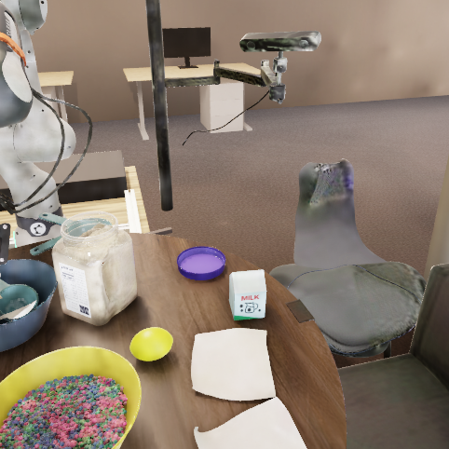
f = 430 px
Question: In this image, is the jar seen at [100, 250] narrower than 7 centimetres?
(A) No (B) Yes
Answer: A

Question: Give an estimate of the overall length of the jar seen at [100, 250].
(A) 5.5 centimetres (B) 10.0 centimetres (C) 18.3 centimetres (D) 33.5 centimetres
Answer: C

